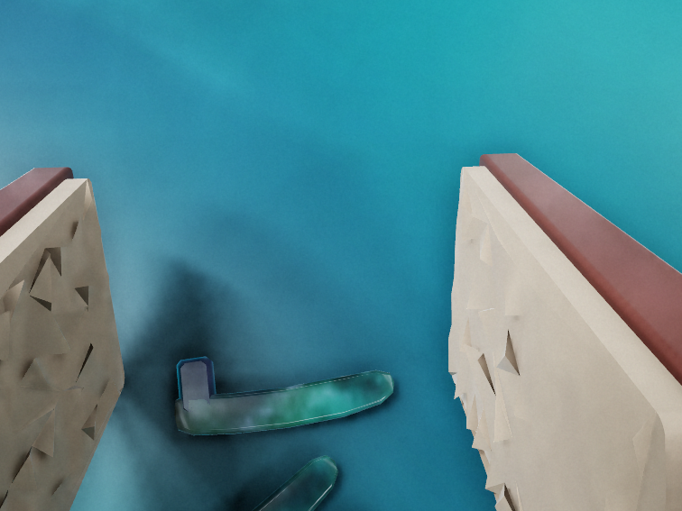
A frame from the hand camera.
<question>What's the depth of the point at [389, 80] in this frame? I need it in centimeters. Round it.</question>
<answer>It's roughly 9 centimeters from the lens.</answer>
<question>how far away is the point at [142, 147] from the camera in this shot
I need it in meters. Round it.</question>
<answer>I'd estimate 0.08 meters.</answer>
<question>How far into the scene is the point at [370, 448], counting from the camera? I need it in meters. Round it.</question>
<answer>That's 0.07 meters.</answer>
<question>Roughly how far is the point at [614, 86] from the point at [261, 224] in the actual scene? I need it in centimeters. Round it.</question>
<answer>approx 5 centimeters</answer>
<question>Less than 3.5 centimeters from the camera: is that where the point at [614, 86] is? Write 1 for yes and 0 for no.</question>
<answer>0</answer>
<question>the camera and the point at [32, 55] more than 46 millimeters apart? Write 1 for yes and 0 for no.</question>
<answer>1</answer>
